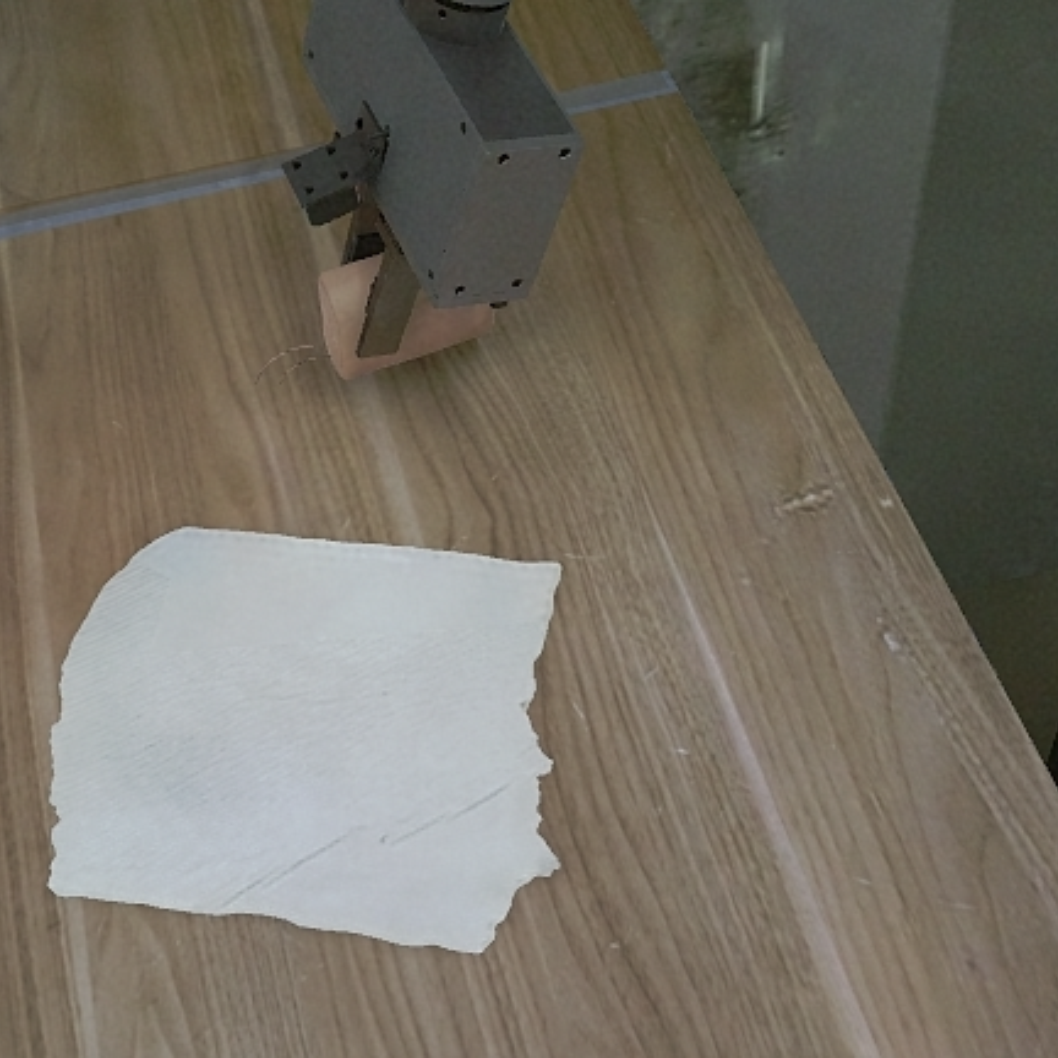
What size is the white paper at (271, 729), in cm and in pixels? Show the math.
Real span ≈ 21.5 cm
Edge pixels: (61, 704), (553, 763)
Span in pixels = √((553 - 61)² + (763 - 704)²) = 496 px
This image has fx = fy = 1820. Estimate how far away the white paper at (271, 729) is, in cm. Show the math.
Depth = focal length × real span / span in pixels = 1820 × 21.5 / 496 = 78.9 cm
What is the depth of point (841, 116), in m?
1.370
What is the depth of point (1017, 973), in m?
0.671
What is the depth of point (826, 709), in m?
0.754
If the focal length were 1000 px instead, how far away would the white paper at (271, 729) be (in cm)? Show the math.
Depth = focal length × real span / span in pixels = 1000 × 21.5 / 496 = 43.3 cm
